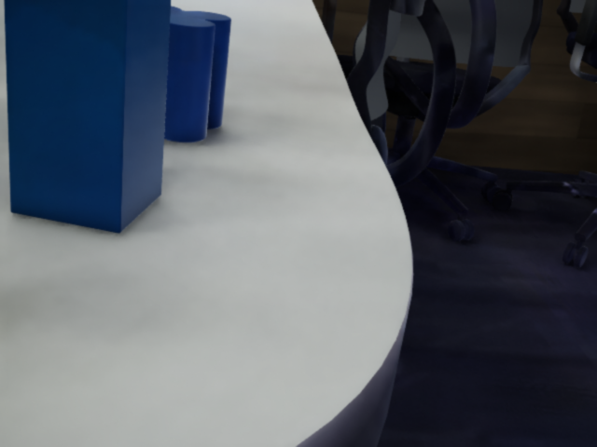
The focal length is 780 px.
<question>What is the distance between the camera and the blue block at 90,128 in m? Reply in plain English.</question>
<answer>Around 0.18 metres.</answer>
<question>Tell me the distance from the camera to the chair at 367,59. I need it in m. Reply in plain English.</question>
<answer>Looks like 1.22 metres.</answer>
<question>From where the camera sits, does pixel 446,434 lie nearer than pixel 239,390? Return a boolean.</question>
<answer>False</answer>
